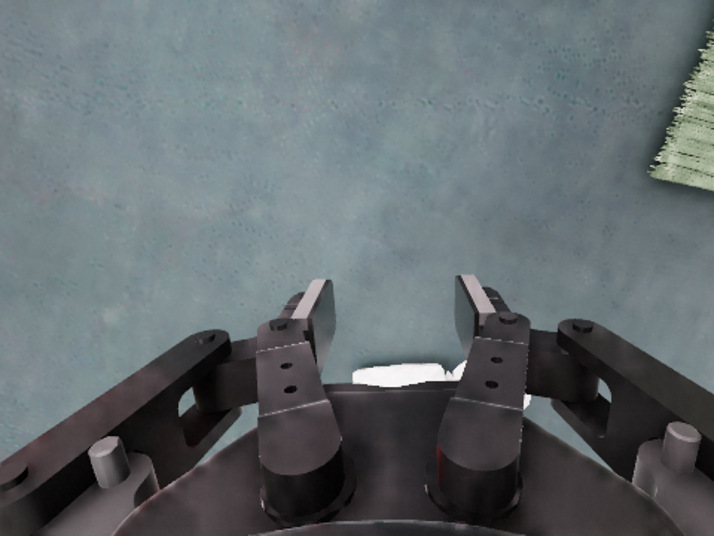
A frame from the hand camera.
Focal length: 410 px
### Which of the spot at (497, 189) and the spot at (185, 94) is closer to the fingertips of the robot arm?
the spot at (497, 189)

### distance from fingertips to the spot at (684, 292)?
17.1 cm

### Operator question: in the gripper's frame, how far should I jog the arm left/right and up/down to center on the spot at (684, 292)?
right 15.7 cm; down 2.0 cm

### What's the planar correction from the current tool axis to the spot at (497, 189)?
right 5.1 cm; up 3.5 cm

